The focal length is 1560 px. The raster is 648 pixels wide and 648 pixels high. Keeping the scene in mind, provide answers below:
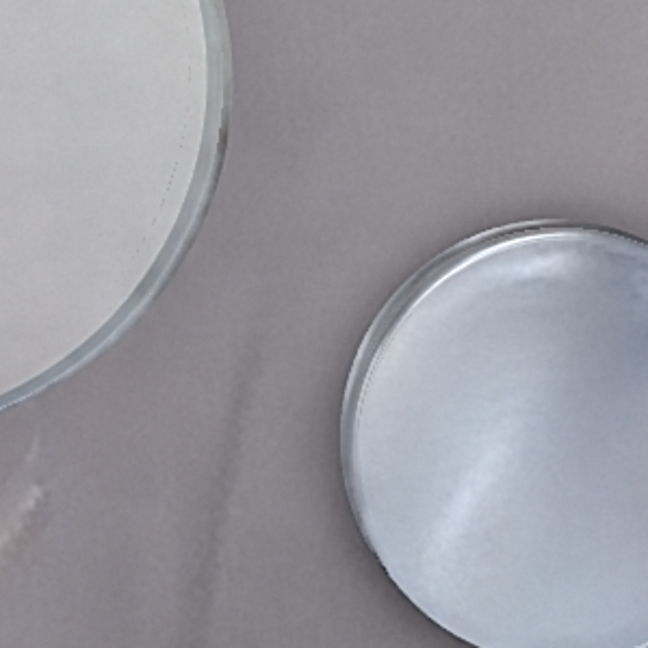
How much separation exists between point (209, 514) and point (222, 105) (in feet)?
0.515

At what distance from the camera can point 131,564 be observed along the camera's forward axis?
0.342 metres

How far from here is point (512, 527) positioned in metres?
0.331

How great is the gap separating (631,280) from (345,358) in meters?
0.063

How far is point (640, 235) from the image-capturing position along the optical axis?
1.115ft

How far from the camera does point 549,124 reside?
13.24 inches

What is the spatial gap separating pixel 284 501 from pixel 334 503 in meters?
0.011

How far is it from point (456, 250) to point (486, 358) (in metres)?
0.026

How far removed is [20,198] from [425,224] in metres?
0.155

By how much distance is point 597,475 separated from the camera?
33.1 cm

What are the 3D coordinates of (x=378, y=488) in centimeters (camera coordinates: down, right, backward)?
(3.5, 1.1, -32.9)

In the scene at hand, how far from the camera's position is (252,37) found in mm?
331

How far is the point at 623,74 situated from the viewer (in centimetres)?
33.6

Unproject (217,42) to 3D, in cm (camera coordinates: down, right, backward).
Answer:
(-3.6, -1.3, -19.6)

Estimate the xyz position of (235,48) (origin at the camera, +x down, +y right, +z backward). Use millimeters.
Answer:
(-59, -19, -331)

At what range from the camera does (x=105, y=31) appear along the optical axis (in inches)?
7.63

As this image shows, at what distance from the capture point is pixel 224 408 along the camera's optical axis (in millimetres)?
340

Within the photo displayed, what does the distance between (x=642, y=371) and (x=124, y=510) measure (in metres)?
0.116
